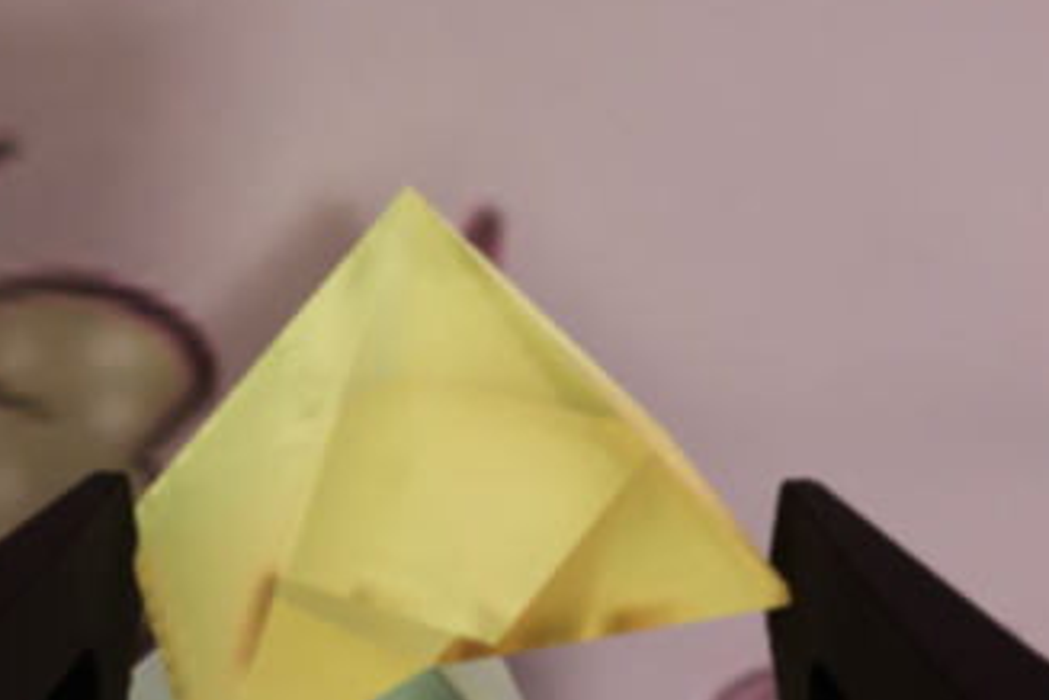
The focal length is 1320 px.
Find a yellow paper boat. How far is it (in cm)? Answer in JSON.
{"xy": [367, 499], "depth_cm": 11.4}
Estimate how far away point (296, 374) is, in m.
0.110
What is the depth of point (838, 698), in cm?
10.1
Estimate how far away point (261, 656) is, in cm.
11.5
